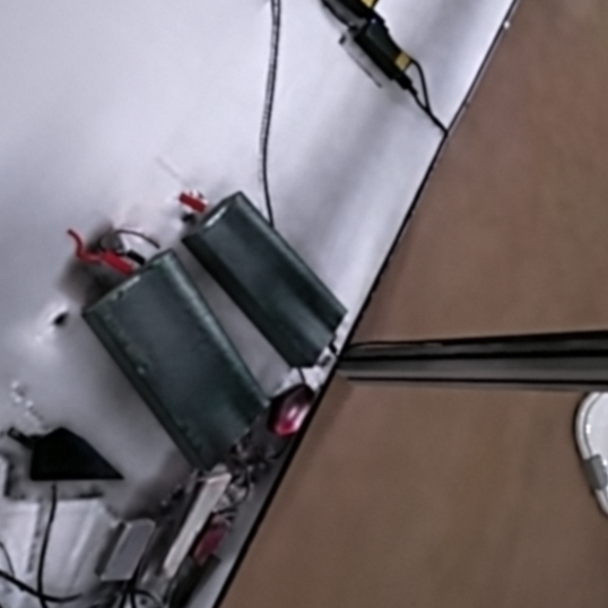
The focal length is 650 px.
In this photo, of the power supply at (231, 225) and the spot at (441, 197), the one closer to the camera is the power supply at (231, 225).
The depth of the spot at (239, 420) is 78.4 cm.
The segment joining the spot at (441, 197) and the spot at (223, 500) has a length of 60.7 cm.
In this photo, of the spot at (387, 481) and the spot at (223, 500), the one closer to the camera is the spot at (223, 500).
